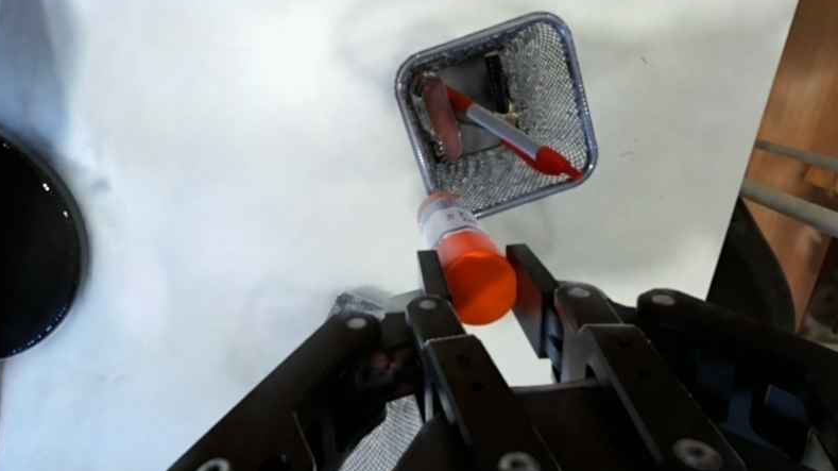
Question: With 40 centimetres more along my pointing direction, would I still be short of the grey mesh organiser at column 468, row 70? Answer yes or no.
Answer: No.

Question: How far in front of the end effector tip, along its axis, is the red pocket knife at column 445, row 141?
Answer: ~18.3 centimetres.

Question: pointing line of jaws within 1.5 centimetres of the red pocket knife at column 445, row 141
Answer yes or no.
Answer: No.

